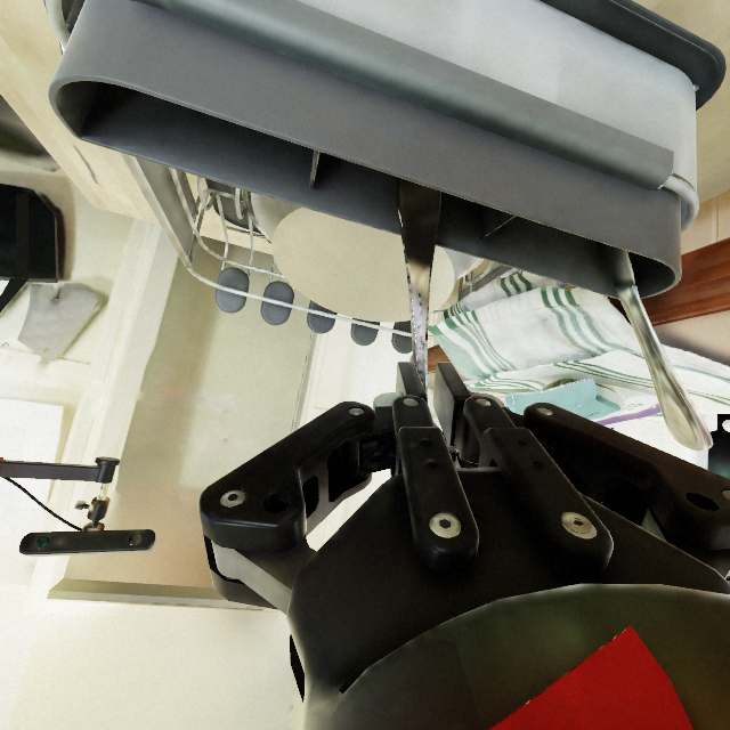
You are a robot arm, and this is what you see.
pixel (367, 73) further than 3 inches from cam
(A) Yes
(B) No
(A)
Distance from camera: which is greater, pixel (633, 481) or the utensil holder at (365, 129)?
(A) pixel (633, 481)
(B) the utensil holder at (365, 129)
(B)
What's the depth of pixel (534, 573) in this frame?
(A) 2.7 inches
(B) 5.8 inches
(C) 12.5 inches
(A)
